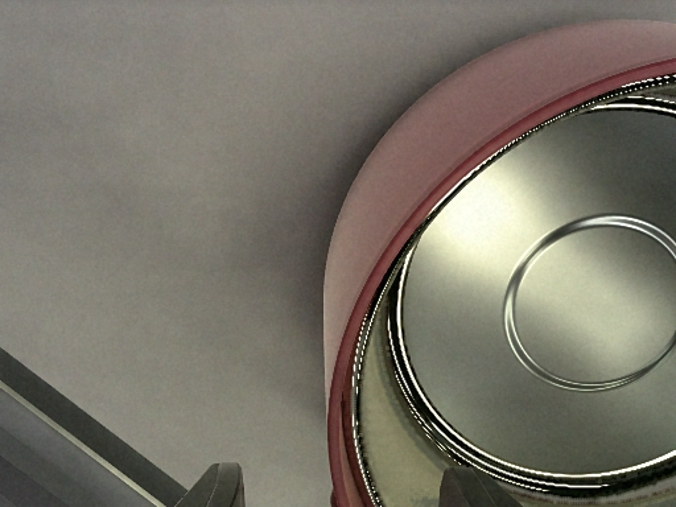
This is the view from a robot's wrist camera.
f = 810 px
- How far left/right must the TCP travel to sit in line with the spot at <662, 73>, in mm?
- The off-center distance of the spot at <662, 73> from the gripper centerline is 51 millimeters to the right.
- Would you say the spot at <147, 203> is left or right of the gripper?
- Relative to the end effector, the spot at <147, 203> falls on the left.
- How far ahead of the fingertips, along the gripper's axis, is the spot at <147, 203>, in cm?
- The axial distance from the jaws to the spot at <147, 203> is 9.3 centimeters.
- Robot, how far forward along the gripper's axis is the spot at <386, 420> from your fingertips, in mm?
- Along the gripper's pointing direction, the spot at <386, 420> lies ahead of the fingertips by 53 millimeters.
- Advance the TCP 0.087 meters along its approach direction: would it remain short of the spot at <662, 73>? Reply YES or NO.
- NO.
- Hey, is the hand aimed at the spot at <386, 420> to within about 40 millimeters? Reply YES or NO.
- NO.
